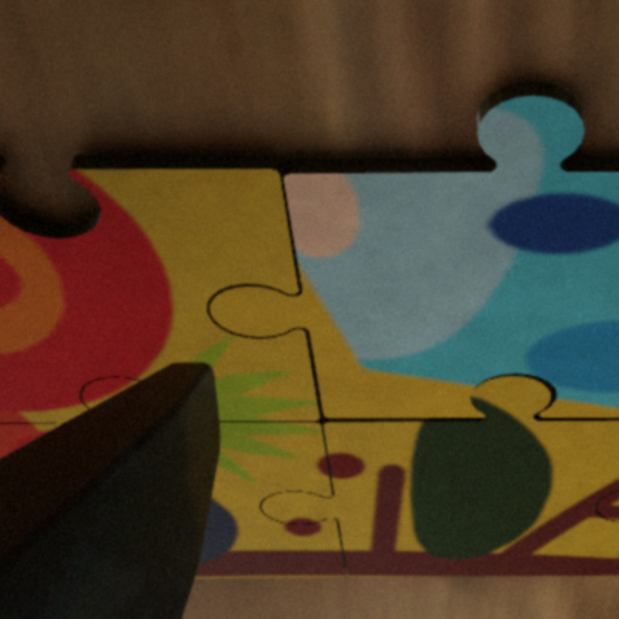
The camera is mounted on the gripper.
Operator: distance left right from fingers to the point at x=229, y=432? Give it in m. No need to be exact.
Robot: Left by 0.04 meters.
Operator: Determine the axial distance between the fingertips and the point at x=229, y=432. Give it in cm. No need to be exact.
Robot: About 4 centimeters.
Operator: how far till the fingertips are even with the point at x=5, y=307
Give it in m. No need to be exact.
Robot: About 0.03 meters.
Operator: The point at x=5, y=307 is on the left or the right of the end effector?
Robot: Left.
